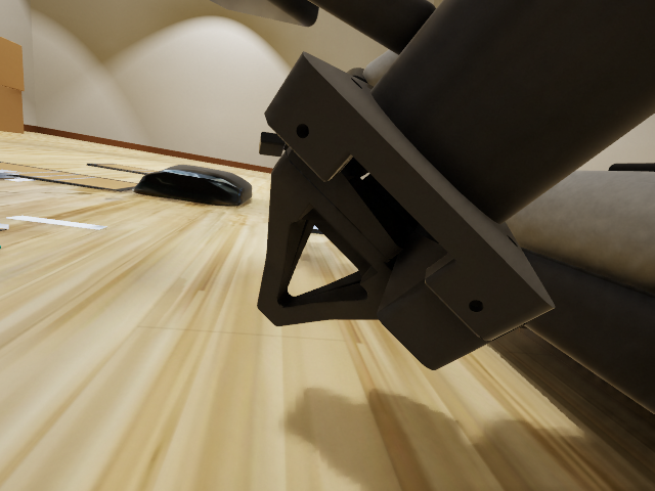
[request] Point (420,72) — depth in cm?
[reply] 7.0 centimeters
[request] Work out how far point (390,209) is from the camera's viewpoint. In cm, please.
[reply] 10.8 centimeters
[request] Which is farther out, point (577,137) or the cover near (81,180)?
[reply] the cover near (81,180)
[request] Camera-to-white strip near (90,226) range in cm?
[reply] 51.3 centimeters
